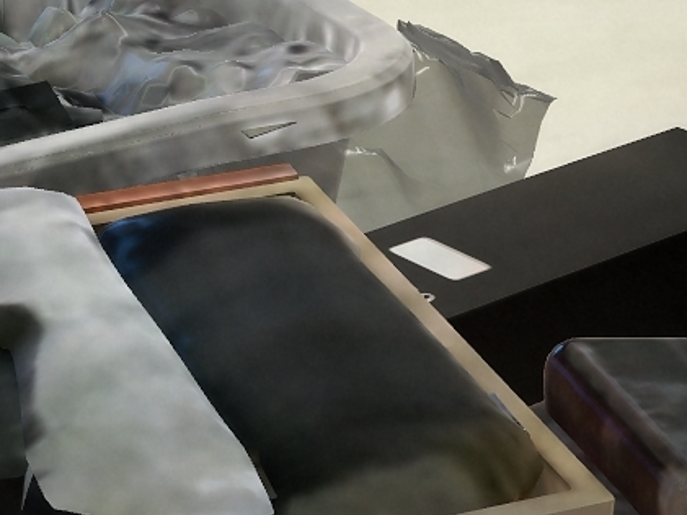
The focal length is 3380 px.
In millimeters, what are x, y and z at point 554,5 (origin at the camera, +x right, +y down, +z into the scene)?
(118, -141, 1891)

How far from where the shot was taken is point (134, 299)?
62.6cm

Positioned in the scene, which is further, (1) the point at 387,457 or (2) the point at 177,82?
(2) the point at 177,82

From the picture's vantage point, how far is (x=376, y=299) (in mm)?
635

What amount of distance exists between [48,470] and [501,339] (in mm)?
367

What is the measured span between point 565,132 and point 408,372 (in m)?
1.115

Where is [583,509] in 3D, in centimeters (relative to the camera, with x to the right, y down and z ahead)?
(4.1, 4.4, 58.3)

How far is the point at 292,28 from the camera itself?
3.596 ft

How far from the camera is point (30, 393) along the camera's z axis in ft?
1.954

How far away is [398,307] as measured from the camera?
2.088 ft

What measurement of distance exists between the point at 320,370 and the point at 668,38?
125.6 centimetres

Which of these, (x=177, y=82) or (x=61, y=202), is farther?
(x=177, y=82)

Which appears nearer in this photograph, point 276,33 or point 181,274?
point 181,274

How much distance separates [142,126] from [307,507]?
0.429 m

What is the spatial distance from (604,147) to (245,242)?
3.466 ft

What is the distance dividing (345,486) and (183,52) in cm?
52.1

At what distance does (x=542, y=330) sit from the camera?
939 millimetres

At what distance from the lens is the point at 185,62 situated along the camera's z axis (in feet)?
3.518

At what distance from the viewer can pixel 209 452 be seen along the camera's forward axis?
0.572m

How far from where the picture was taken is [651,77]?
5.851 ft

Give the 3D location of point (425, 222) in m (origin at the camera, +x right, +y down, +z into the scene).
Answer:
(0.024, -0.010, 0.975)

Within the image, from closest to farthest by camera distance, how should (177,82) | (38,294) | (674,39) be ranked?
1. (38,294)
2. (177,82)
3. (674,39)

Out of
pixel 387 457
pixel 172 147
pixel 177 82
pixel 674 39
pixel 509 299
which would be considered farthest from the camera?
pixel 674 39
